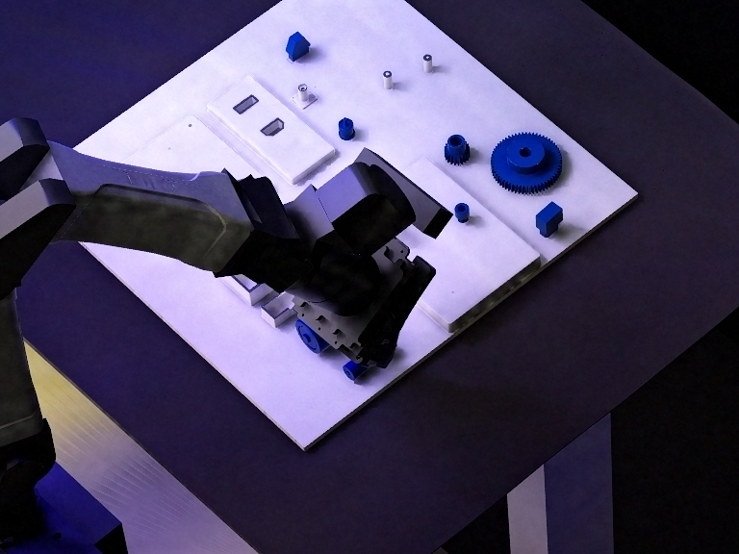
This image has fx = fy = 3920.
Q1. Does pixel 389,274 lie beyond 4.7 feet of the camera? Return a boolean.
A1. True

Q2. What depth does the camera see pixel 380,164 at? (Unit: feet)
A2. Roughly 10.4 feet

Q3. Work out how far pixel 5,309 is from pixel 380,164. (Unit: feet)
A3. Roughly 1.2 feet

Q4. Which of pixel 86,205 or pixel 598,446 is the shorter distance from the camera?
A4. Pixel 86,205

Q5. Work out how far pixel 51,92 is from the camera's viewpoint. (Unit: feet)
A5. Roughly 11.5 feet

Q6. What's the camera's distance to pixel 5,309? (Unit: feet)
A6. Roughly 9.8 feet

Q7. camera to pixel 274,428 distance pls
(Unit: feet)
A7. Roughly 10.8 feet

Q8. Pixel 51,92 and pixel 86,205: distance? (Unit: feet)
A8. Roughly 2.0 feet

